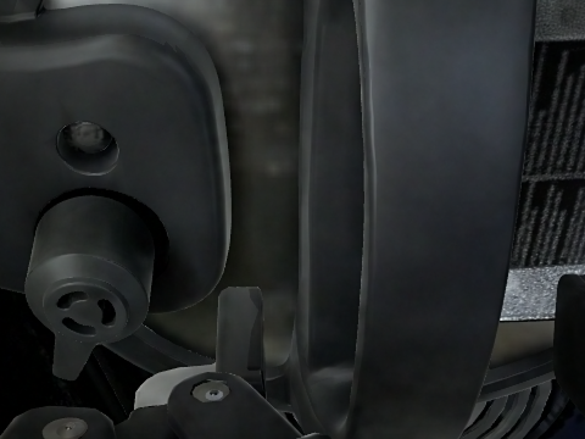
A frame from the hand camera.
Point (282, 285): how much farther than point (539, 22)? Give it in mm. 43 millimeters
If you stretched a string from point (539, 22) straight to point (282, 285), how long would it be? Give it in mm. 92 millimeters
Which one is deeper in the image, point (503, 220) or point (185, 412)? point (503, 220)
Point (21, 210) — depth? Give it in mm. 205 millimeters
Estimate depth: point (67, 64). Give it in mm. 180 millimeters
